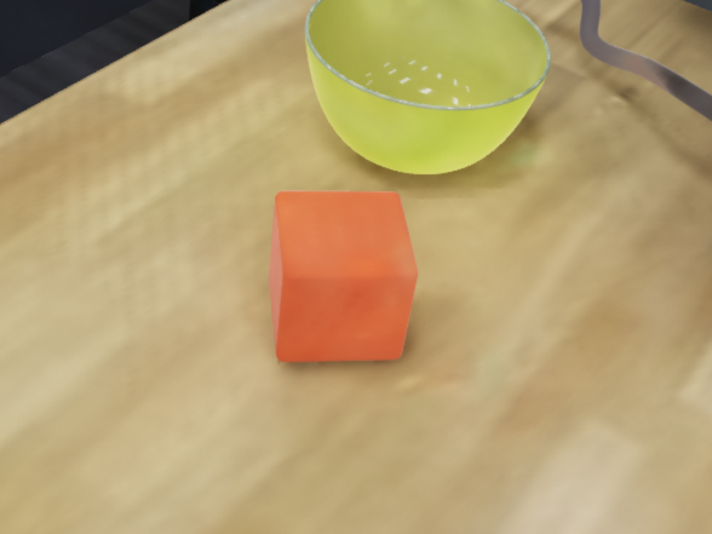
Tell me if the spot at x=352, y=303 is beyond 20 centimeters from the camera.
=> Yes
how far apart the yellow bowl near x=383, y=59 and the orange block near x=334, y=288
[cm] Number only.
=> 20.7
What's the camera's distance to the spot at x=488, y=36 in cm? Number only.
=> 55.6
How far back from the lens is the orange block near x=334, y=288 in cm? Number only.
=> 40.1
Tell me how far it is between the spot at x=478, y=22 and the spot at x=484, y=120. [cm] Number only.
=> 9.9
distance from camera to the yellow bowl near x=383, y=59 in cm? Number only.
=> 56.9
what is distance of the spot at x=443, y=42 to the camera
[cm] Number only.
=> 56.8
Q: distance between the spot at x=431, y=162 and the spot at x=314, y=30 in cm? Number only.
=> 9.0
